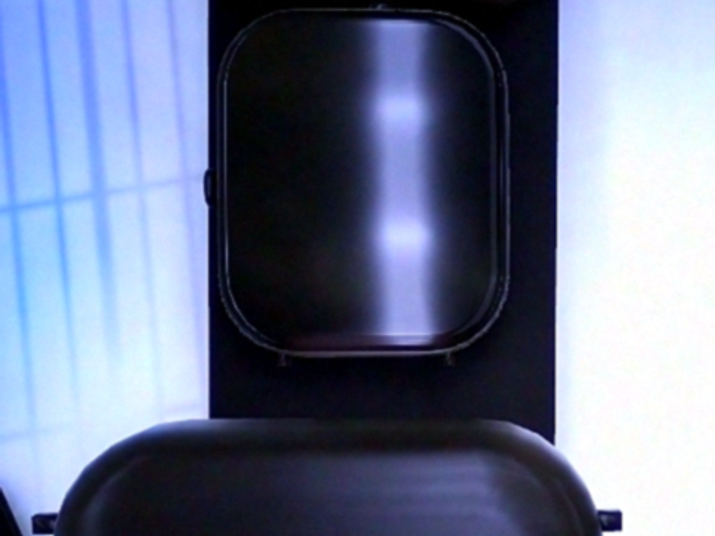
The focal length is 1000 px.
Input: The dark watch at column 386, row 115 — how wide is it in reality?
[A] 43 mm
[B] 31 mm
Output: A
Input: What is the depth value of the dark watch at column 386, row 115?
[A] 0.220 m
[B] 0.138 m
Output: B
